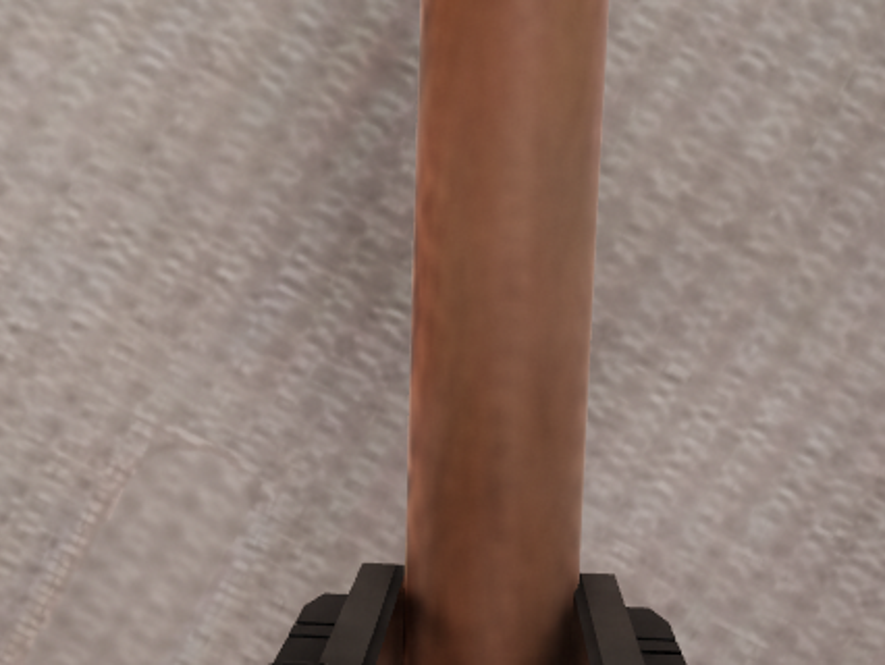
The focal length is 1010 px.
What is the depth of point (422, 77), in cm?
13.2
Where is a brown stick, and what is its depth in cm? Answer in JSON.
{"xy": [474, 90], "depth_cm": 12.6}
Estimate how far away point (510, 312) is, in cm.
12.9
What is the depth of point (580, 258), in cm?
13.3
